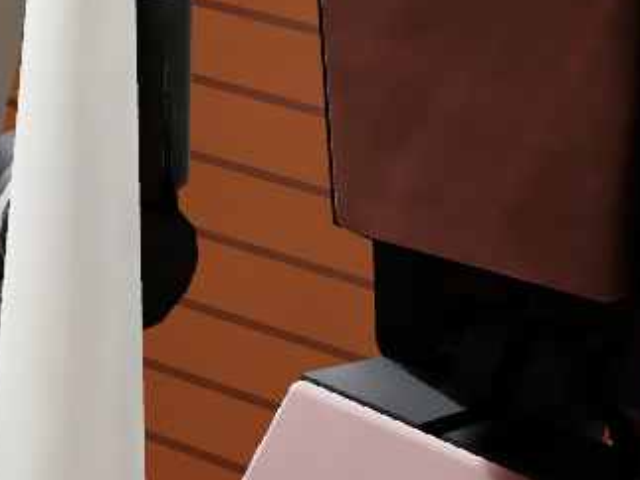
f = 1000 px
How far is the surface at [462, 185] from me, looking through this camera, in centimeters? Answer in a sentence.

The surface at [462, 185] appears at a camera distance of 6.7 cm.

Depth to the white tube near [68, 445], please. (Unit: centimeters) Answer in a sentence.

The white tube near [68, 445] has a depth from the camera of 7.9 cm.

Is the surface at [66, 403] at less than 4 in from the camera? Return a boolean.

true

